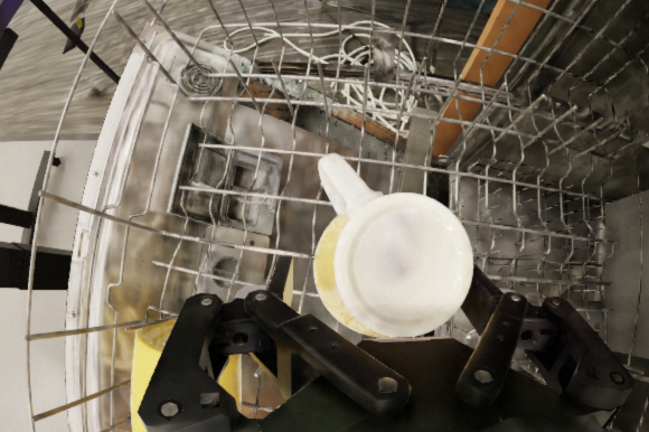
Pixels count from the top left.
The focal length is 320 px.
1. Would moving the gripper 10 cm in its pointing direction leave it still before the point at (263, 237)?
Yep
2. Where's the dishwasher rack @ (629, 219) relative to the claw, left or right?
Right.
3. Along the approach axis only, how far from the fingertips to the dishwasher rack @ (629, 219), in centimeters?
Still 5.4 cm.
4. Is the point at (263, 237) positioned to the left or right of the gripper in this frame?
Should be left.
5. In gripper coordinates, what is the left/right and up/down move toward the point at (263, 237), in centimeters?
The gripper should go 10.0 cm to the left and 6.3 cm down.
